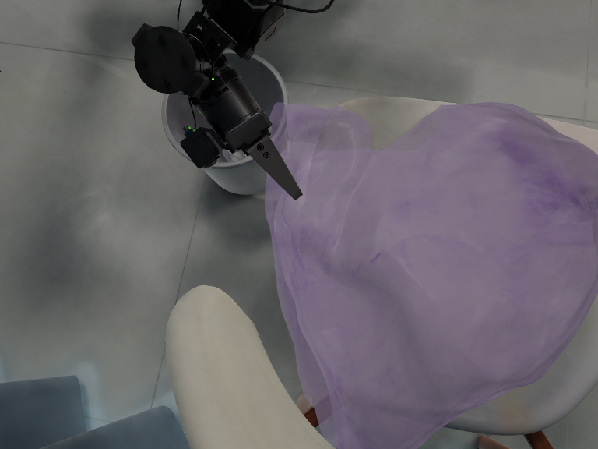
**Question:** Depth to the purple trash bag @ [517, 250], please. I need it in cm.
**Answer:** 48.7cm

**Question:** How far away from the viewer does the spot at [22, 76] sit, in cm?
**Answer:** 116.7cm

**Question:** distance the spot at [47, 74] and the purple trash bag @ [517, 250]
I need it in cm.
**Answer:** 114.1cm

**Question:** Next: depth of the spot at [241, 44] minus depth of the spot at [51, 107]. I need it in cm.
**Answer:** -63.6cm

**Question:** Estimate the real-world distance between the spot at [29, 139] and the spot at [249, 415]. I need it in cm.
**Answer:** 111.6cm

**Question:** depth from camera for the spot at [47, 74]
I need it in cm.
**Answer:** 116.4cm

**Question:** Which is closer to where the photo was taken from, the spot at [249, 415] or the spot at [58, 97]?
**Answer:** the spot at [249, 415]

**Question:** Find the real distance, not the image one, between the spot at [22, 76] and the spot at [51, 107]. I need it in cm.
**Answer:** 11.8cm

